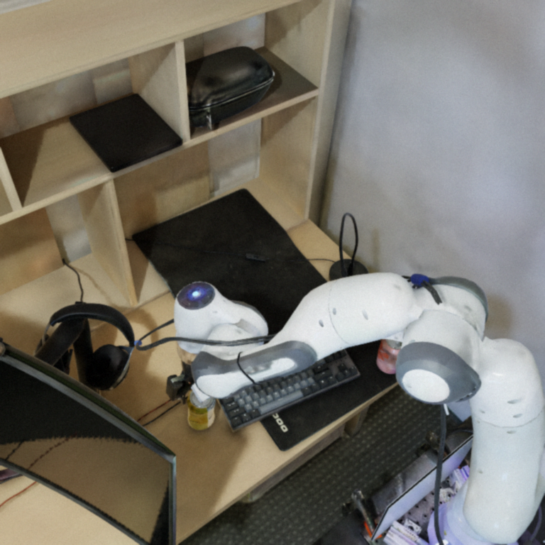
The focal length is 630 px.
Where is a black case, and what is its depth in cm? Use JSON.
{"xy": [229, 89], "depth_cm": 140.4}
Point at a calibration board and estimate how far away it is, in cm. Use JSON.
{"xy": [396, 508], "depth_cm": 126.2}
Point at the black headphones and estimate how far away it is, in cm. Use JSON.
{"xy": [103, 367], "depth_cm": 143.7}
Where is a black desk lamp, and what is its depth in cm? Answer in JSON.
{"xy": [348, 265], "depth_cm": 182.8}
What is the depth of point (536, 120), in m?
1.538
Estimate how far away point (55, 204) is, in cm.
167.3
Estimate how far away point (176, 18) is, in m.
1.245
